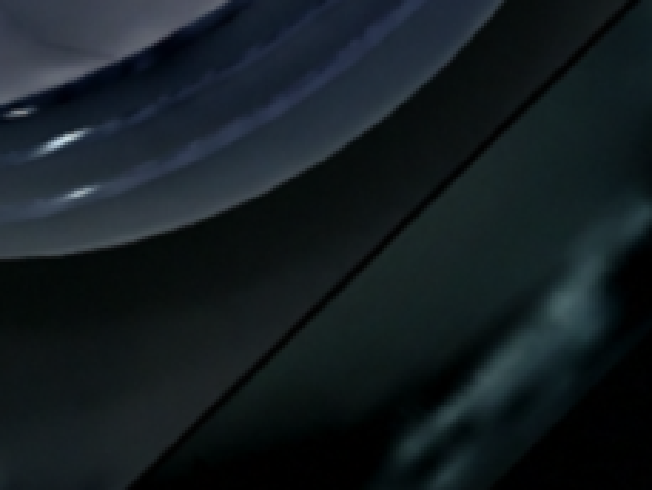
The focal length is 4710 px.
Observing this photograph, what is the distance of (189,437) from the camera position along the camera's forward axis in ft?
2.397

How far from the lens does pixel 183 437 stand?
28.78 inches

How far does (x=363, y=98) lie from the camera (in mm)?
680

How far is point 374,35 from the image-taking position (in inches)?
26.22

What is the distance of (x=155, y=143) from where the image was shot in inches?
26.34
